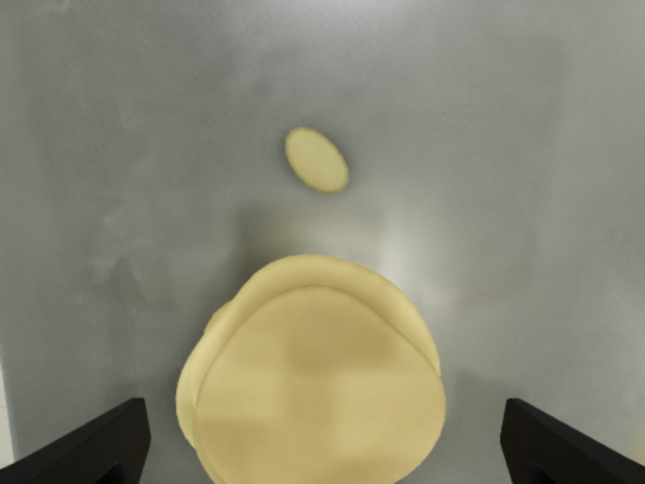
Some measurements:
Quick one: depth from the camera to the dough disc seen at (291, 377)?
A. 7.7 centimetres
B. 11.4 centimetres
B
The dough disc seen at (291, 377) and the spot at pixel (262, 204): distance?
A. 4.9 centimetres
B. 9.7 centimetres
A
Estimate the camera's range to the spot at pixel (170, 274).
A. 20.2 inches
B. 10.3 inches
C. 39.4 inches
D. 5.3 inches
D
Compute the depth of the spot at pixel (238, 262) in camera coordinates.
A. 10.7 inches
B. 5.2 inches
B
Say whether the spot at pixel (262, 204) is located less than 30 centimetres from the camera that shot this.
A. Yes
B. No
A
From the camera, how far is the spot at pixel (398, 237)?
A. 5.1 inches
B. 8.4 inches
A
